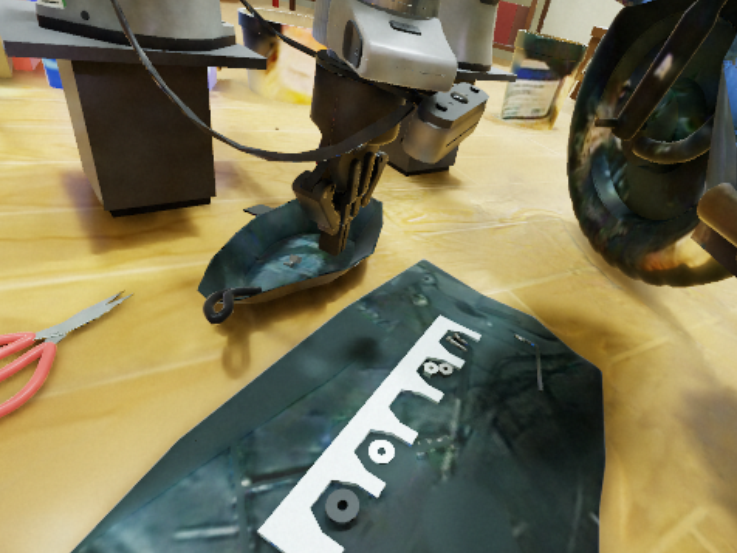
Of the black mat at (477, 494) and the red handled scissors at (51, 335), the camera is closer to the black mat.
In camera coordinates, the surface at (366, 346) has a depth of 0.418 metres.
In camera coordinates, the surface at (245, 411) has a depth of 0.345 metres.
